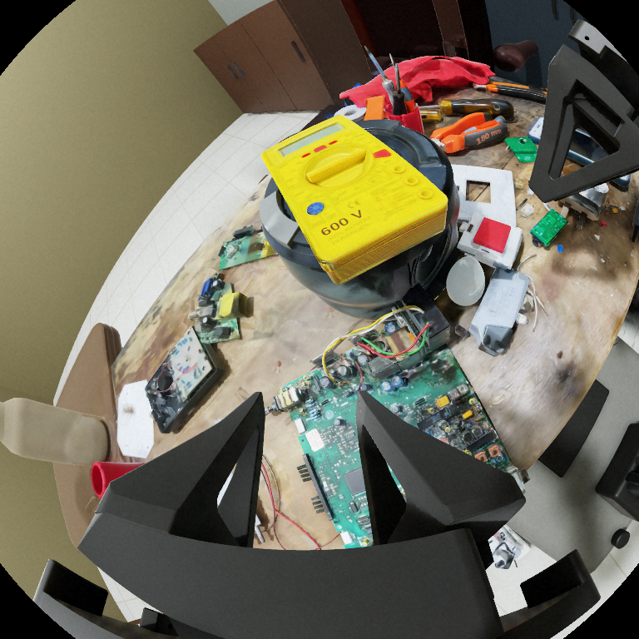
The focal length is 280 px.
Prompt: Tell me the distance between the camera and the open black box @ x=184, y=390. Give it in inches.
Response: The camera is separated from the open black box @ x=184, y=390 by 11.5in.

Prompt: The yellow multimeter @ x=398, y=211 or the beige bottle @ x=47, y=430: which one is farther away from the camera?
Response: Of the yellow multimeter @ x=398, y=211 and the beige bottle @ x=47, y=430, the one farther from the camera is the beige bottle.

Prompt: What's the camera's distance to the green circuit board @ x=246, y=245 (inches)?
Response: The green circuit board @ x=246, y=245 sits 14.4in from the camera.

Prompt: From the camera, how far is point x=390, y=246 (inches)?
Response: Along the camera's viewing axis, point x=390, y=246 is 5.2in out.

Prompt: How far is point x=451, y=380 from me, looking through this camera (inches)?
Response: Point x=451, y=380 sits 8.2in from the camera.

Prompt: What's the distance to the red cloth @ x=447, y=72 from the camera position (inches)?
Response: The red cloth @ x=447, y=72 sits 12.0in from the camera.

